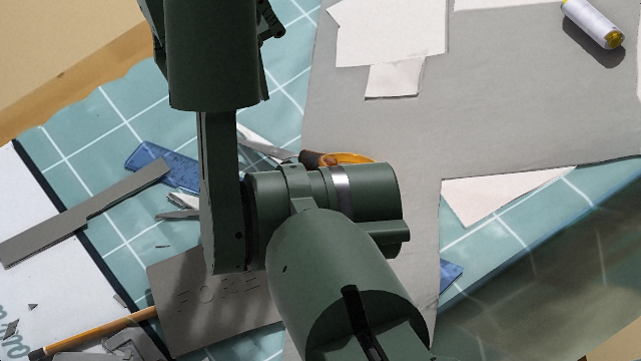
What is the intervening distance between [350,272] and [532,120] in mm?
465

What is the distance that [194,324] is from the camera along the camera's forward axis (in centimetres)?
164.6

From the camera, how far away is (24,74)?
3.137 meters

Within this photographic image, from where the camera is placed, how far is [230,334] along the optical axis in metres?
1.633

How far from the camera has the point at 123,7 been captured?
3183 mm

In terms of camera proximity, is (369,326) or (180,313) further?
(180,313)

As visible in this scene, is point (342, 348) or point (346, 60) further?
point (346, 60)

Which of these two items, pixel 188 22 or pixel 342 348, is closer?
pixel 342 348

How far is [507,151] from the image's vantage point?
1.693 meters

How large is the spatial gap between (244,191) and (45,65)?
1.734 meters

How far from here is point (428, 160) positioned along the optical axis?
170.7 cm

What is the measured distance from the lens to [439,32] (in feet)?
5.897

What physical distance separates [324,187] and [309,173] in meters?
0.018

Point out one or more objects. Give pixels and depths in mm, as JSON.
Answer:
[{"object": "small white paper", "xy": [392, 80], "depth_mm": 1774}, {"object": "blue ruler", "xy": [178, 173], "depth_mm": 1765}, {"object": "orange pencil", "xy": [88, 336], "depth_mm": 1665}, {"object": "long grey strip", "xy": [54, 224], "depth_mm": 1761}, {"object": "white thread spool", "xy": [589, 16], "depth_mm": 1743}, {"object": "large white paper", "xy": [473, 208], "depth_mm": 1663}]

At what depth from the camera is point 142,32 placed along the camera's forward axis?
74.59 inches

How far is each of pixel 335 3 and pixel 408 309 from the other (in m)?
0.636

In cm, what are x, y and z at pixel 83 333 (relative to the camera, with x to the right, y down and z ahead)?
(-18.6, 12.0, 166.6)

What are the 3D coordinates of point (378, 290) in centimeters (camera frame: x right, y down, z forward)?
(3.4, 6.5, 125.6)
